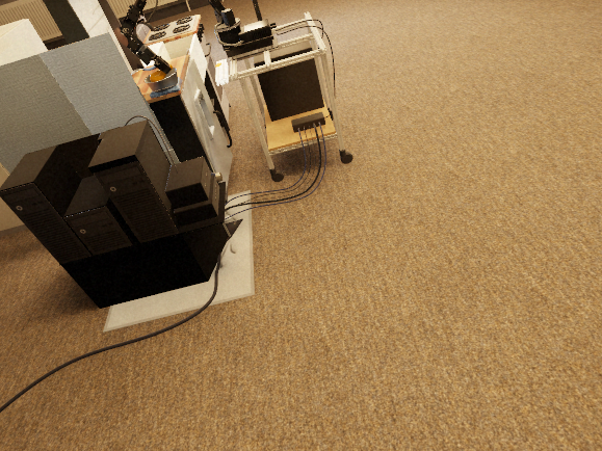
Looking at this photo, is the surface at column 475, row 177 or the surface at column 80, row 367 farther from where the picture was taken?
the surface at column 475, row 177

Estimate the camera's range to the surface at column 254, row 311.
135 cm

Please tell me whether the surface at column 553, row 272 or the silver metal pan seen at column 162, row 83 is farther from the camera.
the silver metal pan seen at column 162, row 83

